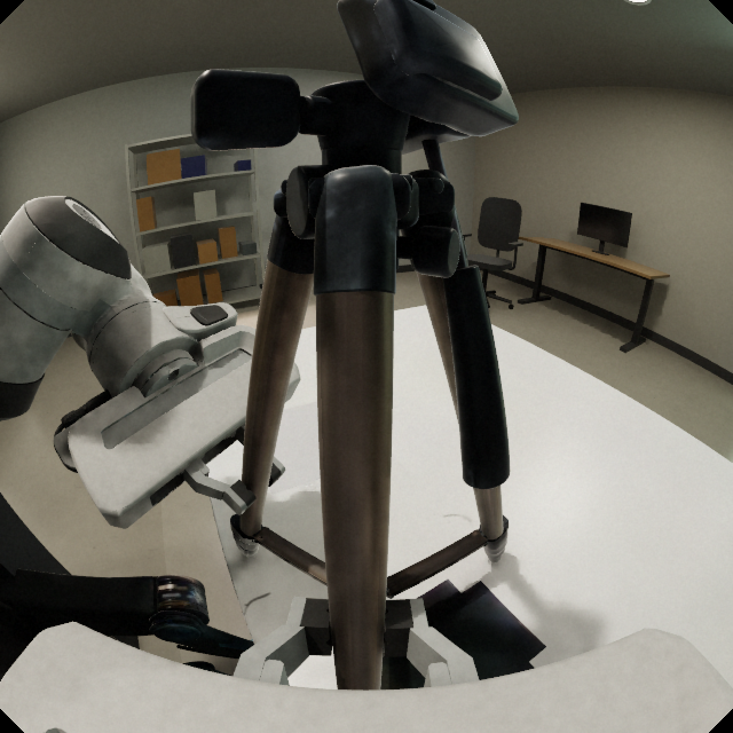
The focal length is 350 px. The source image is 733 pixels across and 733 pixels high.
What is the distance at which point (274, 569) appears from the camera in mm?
317

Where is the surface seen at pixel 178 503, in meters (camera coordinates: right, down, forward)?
(-0.787, 0.571, 1.218)

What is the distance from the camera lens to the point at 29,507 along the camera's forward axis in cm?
100.5

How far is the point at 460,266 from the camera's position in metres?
0.109

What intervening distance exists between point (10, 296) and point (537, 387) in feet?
2.494

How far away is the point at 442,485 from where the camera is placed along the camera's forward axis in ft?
1.406

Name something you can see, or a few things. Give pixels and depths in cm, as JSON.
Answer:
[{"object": "tripod", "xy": [449, 100], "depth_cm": 6.4}]

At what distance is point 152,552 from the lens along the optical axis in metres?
0.990

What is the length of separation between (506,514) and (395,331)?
575 mm

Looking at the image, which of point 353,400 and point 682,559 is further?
point 682,559

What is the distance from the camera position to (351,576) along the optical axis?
8.5 cm

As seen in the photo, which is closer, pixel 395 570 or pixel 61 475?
pixel 395 570

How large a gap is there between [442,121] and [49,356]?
0.917 ft

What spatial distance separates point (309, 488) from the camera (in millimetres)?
425

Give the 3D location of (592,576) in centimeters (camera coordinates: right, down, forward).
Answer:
(25.5, 23.7, 28.0)

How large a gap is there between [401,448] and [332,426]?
432 mm

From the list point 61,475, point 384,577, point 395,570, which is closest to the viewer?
point 384,577

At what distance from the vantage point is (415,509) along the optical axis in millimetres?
395
